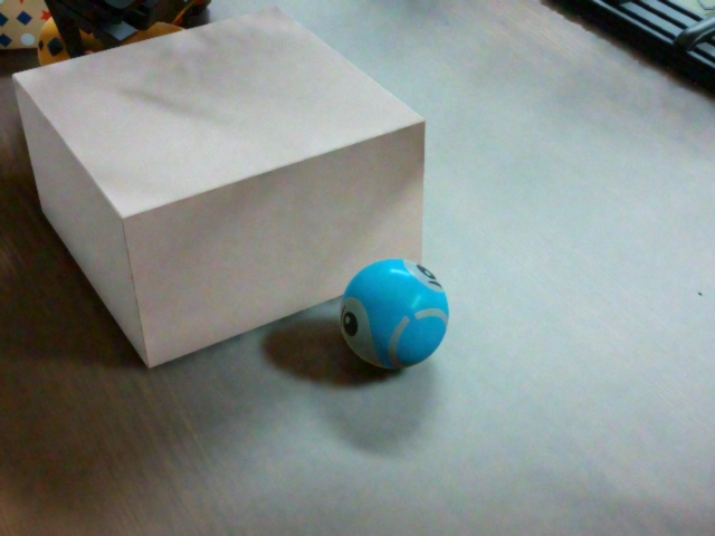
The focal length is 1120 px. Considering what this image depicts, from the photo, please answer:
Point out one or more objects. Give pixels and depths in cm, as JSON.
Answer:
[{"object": "blue ball", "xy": [394, 309], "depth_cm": 58.5}, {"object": "white box", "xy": [206, 238], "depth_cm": 59.8}]

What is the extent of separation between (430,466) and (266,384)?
0.106 meters

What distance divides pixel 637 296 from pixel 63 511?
0.351 metres

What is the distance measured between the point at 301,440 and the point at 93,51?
1.236 feet

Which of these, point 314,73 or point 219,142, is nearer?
point 219,142

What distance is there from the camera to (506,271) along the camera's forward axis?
0.693 meters

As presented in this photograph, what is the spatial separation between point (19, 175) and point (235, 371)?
0.868 ft

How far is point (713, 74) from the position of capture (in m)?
0.860

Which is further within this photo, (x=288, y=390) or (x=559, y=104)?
(x=559, y=104)

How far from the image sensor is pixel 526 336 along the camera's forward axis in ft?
2.114

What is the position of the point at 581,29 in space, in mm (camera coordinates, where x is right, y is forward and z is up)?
(192, 960, 205)

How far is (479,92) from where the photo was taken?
875 mm

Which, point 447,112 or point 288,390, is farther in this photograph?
point 447,112

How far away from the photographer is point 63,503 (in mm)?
550

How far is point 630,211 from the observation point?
2.438 ft

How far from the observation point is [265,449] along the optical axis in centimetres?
57.7

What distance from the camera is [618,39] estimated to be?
944 mm

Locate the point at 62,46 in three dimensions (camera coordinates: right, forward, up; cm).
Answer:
(-21.6, 81.8, 16.2)
